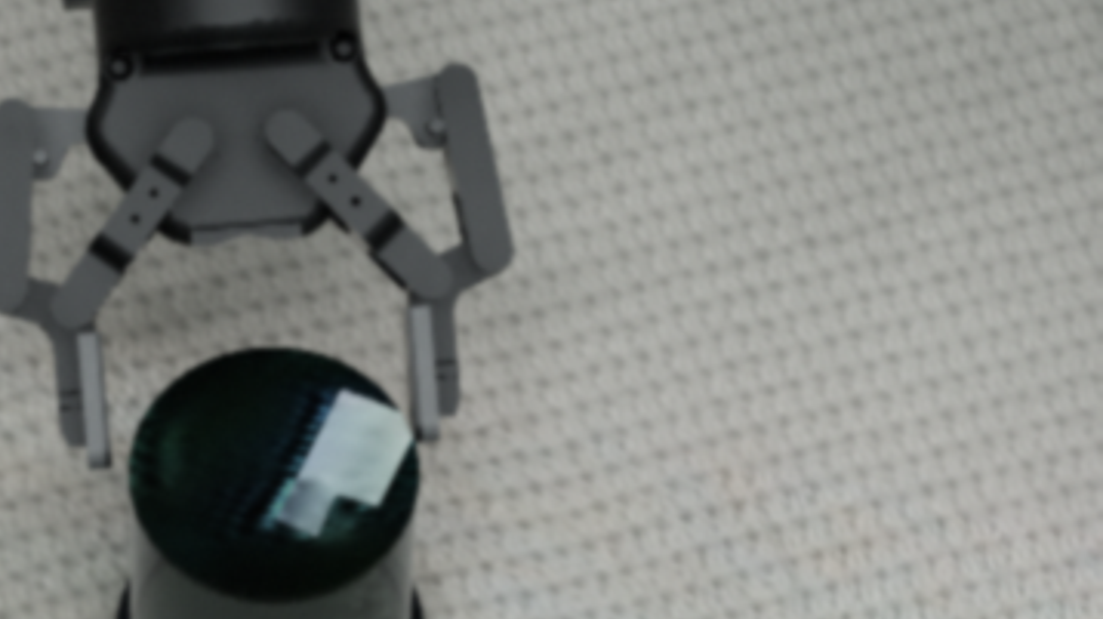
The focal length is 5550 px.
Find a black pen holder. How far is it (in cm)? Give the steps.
Pixel: (312, 500)
Edges: (129, 560), (412, 560)
Size in pixels = 412 - 129 = 283 px
Real size ≈ 8.0 cm
Depth = focal length · real size / size in pixels = 5550 · 8.0 / 283 = 156.9 cm
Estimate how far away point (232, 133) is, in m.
1.548
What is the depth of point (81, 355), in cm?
154.4
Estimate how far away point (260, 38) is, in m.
1.527
